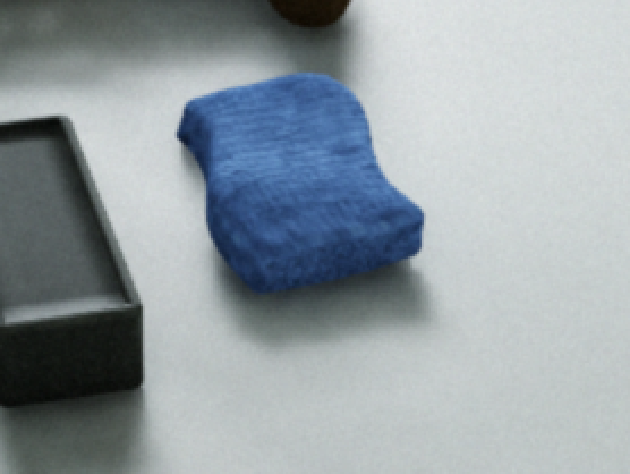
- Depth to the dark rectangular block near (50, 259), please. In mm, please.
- 952 millimeters
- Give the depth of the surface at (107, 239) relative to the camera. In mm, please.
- 960 millimeters
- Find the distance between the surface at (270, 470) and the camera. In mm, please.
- 910 millimeters
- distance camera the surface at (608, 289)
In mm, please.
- 996 millimeters
